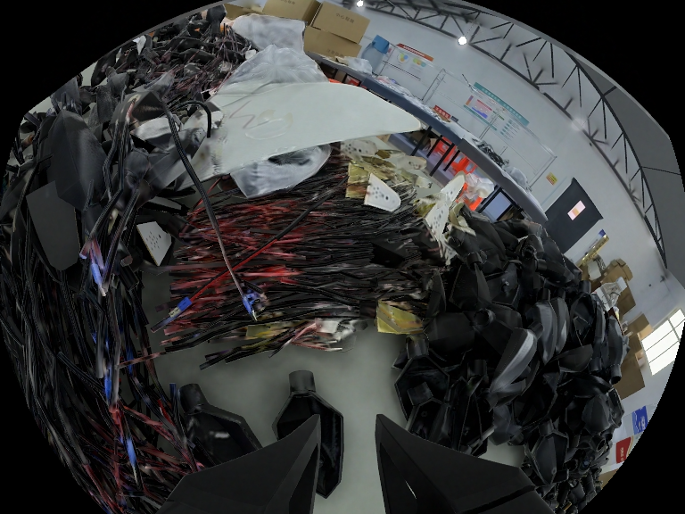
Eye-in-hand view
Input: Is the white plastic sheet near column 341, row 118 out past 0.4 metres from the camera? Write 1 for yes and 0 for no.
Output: 0
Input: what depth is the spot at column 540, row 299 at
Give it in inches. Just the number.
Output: 7.9
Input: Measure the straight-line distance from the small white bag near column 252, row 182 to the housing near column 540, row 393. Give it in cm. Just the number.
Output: 34.1
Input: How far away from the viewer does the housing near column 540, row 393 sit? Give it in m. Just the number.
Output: 0.160
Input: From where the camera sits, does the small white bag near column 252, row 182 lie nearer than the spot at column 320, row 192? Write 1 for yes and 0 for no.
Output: 1
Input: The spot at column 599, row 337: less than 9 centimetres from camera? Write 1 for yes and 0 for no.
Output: 0
